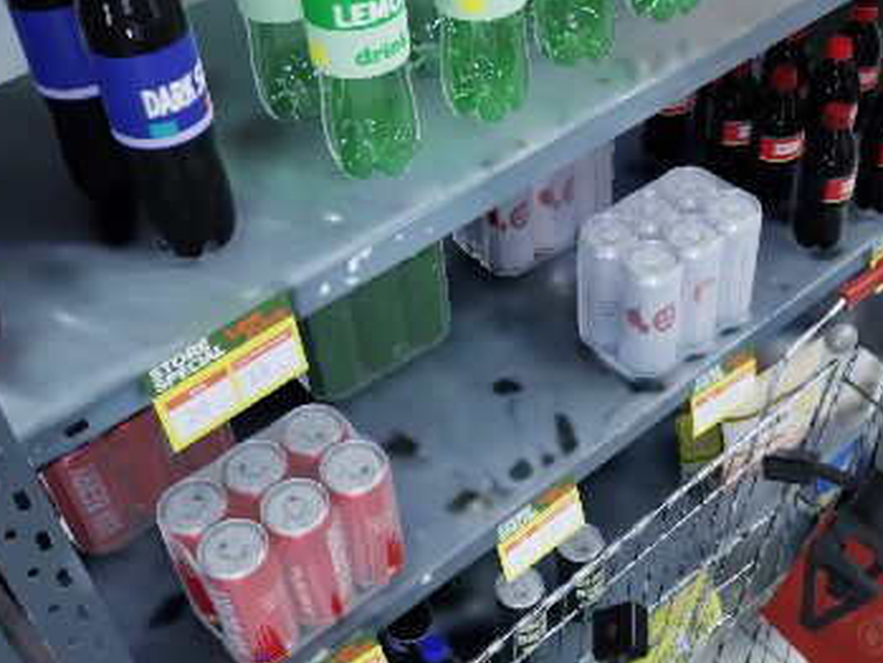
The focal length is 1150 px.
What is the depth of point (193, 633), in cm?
98.3
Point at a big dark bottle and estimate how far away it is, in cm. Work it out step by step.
Location: (183, 196)
Edges: (101, 97), (199, 64)
Apparent size = sqrt((199 - 101)**2 + (97 - 64)**2) = 103 px
Actual size ~ 5.8 cm
Depth = focal length * actual size / apparent size = 1150 * 5.8 / 103 = 64.8 cm
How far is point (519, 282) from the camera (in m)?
1.287
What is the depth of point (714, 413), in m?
1.218
